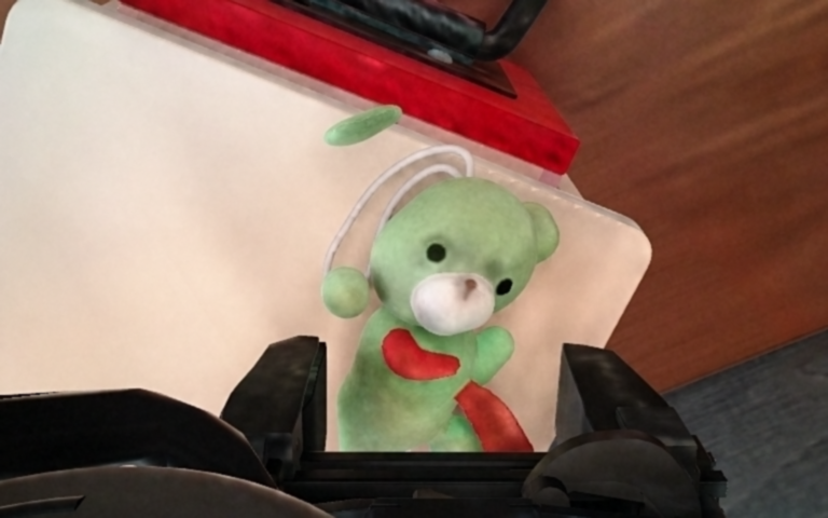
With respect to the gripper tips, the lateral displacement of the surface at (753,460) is 112mm to the right.
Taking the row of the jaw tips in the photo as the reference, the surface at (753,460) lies below it.
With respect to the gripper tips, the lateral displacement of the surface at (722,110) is 96mm to the right.
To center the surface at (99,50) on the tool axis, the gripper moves 73mm to the left and 73mm up.
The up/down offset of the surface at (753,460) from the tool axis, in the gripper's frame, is 77mm down.
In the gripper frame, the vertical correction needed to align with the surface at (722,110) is 42mm up.
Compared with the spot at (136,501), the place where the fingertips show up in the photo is higher.
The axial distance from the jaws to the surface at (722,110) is 117mm.
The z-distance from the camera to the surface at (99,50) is 195mm.
